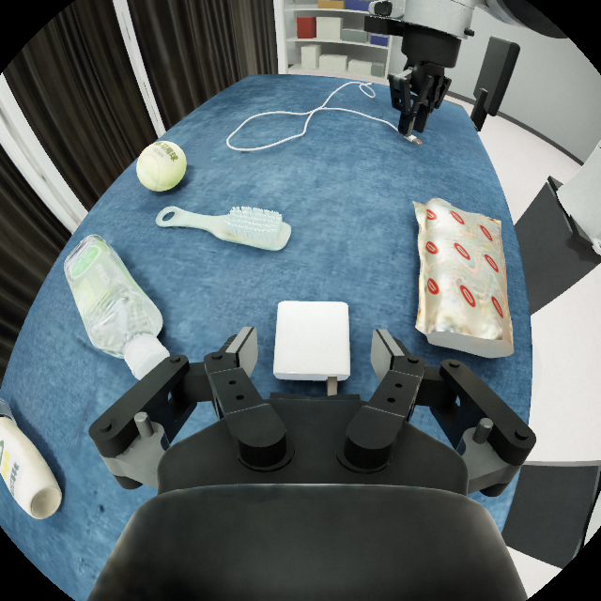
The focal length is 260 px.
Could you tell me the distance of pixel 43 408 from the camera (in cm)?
16.2

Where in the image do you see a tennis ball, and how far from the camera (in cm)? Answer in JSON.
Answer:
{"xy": [163, 166], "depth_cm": 23.9}

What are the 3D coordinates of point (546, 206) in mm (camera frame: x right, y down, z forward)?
(480, -185, 319)

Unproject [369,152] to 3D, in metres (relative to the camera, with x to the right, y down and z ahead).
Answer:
(0.094, -0.201, 0.305)

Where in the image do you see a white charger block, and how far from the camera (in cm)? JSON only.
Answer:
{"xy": [299, 325], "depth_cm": 17.1}

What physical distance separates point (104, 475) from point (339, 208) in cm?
34.4

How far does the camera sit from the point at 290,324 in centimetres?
17.1

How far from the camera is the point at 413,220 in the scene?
0.247m

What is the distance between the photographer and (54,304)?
0.217 meters

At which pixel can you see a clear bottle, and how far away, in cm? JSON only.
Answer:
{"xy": [110, 286], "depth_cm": 15.7}

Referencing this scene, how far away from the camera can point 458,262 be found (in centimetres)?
17.3

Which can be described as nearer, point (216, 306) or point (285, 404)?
point (285, 404)

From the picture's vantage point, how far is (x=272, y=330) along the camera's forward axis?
0.199 meters

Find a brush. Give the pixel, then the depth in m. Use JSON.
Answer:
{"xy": [258, 225], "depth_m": 0.219}

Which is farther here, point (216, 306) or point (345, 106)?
point (345, 106)

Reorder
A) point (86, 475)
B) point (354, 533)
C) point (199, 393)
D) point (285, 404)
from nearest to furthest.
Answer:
1. point (354, 533)
2. point (285, 404)
3. point (199, 393)
4. point (86, 475)

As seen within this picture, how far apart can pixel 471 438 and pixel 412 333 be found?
0.136 meters

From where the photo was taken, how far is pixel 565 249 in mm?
285

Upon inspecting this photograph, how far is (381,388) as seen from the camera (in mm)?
76

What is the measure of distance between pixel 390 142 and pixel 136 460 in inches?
16.84

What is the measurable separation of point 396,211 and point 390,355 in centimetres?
19.4
